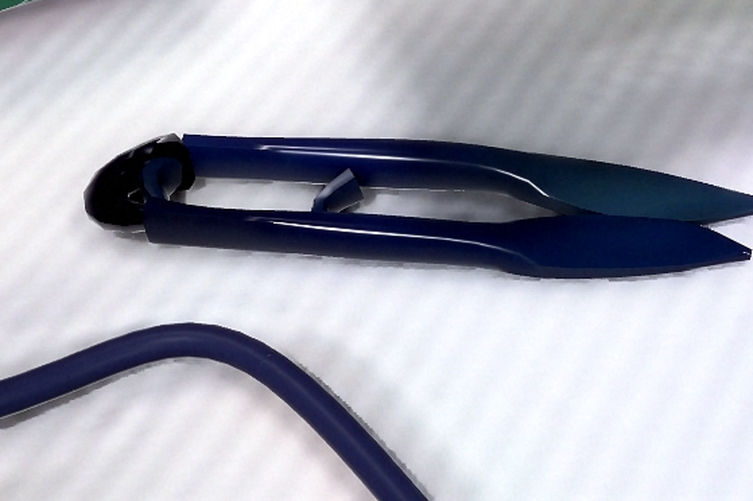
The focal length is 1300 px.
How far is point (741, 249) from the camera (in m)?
0.21
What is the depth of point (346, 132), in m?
0.24
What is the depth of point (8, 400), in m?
0.20
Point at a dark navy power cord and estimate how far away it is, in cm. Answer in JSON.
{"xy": [375, 469], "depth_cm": 18.7}
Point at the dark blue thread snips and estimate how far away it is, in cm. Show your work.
Pixel: (632, 232)
Endpoints: (94, 174), (711, 229)
Span in the image = sqrt((711 - 94)**2 + (229 - 174)**2) = 619 px
True span ~ 10.7 cm
Distance from the camera = focal length * true span / span in the image = 1300 * 10.7 / 619 = 22.5 cm
